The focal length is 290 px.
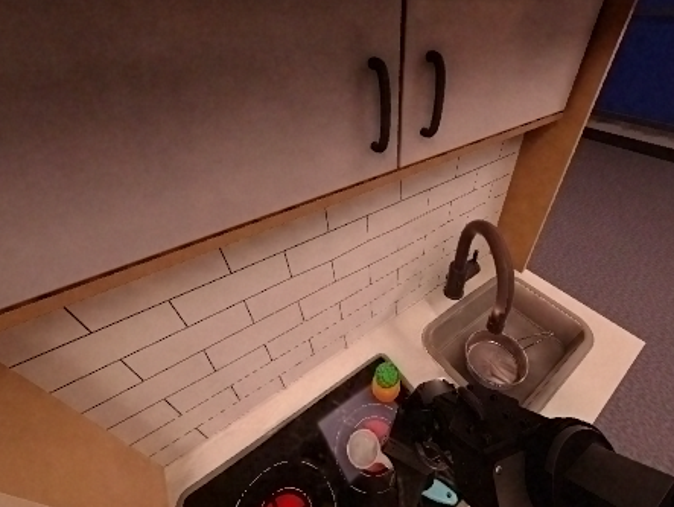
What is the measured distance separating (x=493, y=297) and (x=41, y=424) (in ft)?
1.89

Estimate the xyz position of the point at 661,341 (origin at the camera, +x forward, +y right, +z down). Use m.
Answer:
(0.971, 1.292, 0.349)

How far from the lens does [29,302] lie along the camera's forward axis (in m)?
0.18

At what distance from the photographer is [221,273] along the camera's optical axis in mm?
280

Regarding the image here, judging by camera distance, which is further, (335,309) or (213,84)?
(335,309)

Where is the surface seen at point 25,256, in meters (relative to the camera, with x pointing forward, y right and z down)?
(0.166, -0.141, 0.000)

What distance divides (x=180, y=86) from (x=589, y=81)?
1.447 feet

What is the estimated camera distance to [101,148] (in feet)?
0.51

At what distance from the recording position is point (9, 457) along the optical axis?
21.3 cm

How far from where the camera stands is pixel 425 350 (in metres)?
0.43

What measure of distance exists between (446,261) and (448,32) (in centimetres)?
35.7

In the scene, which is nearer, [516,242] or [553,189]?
[553,189]

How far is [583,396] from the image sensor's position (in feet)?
1.15

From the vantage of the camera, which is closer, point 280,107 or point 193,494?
point 280,107

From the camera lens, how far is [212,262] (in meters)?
0.27

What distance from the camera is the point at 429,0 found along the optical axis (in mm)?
181

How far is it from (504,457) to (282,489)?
0.996 ft
